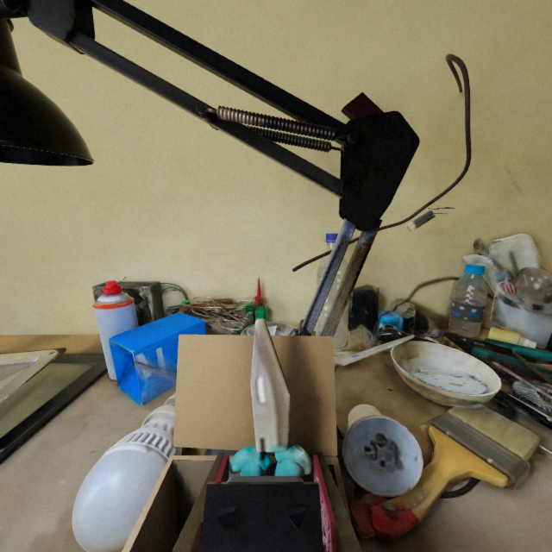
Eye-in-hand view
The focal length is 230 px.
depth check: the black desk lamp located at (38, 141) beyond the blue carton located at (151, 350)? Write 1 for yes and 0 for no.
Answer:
0
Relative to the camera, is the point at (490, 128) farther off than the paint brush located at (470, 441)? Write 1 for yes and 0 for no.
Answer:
1
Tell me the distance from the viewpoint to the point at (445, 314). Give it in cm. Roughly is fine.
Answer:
About 55 centimetres from the camera.
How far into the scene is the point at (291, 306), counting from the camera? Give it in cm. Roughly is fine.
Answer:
It's about 54 centimetres away.
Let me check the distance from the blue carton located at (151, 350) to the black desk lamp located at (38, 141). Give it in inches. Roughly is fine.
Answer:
10 inches or so.
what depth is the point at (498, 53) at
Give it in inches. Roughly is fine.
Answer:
Estimated at 17 inches.
